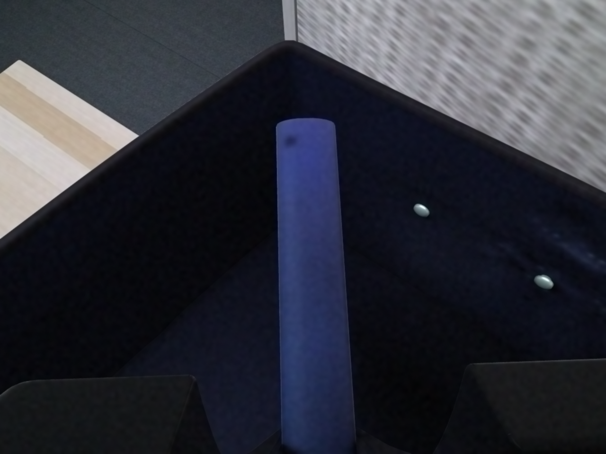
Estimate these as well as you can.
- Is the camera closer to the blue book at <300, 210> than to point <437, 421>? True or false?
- true
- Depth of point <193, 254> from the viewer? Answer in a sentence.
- It's about 33.6cm away.
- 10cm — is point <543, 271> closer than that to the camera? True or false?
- false
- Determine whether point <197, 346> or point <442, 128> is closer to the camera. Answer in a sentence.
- It's point <442, 128>.
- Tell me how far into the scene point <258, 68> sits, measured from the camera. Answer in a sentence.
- I'd estimate 25.6cm.
